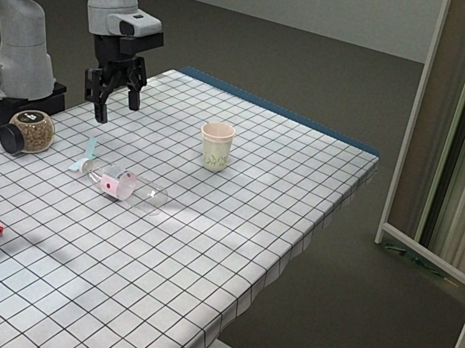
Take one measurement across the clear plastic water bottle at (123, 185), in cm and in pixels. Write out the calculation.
Physical size ≈ 5.9 cm
Edge pixels: (117, 198), (131, 171)
Apparent size = √((131 − 117)² + (198 − 171)²) = 30 px
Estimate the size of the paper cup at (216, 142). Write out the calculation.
Physical size ≈ 10.9 cm
Edge pixels: (214, 171), (219, 122)
Apparent size = √((219 − 214)² + (171 − 122)²) = 49 px
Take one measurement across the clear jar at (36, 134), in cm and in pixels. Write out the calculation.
Physical size ≈ 10.0 cm
Edge pixels: (26, 111), (43, 150)
Apparent size = √((43 − 26)² + (150 − 111)²) = 43 px
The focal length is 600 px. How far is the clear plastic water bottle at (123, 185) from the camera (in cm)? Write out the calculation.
Depth = focal length × physical size ÷ apparent size = 600 × 5.9 ÷ 30 = 118.0 cm
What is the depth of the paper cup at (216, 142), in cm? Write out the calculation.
Depth = focal length × physical size ÷ apparent size = 600 × 10.9 ÷ 49 = 133.5 cm
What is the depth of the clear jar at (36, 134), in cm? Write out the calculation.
Depth = focal length × physical size ÷ apparent size = 600 × 10.0 ÷ 43 = 139.5 cm
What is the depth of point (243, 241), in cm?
110.9
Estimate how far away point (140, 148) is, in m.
1.39
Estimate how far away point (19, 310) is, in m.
0.91
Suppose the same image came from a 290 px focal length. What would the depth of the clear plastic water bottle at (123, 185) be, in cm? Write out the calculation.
Depth = focal length × physical size ÷ apparent size = 290 × 5.9 ÷ 30 = 57.0 cm
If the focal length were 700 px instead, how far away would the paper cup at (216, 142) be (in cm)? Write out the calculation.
Depth = focal length × physical size ÷ apparent size = 700 × 10.9 ÷ 49 = 155.7 cm
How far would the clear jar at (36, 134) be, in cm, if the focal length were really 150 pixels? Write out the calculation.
Depth = focal length × physical size ÷ apparent size = 150 × 10.0 ÷ 43 = 34.9 cm
